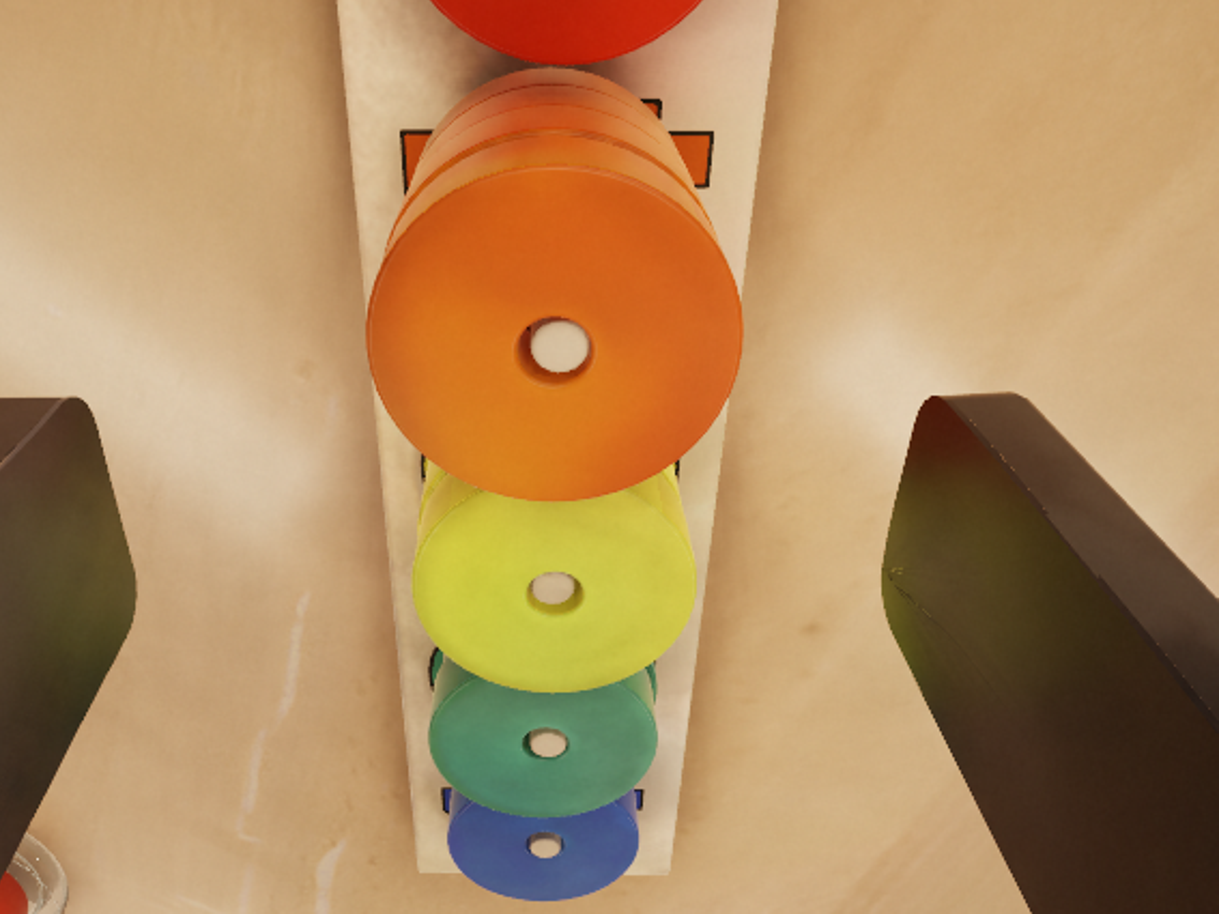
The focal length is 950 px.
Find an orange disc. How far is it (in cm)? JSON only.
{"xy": [609, 420], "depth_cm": 9.6}
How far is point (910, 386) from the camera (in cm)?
15.5
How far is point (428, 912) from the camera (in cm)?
22.9
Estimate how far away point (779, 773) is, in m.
0.20
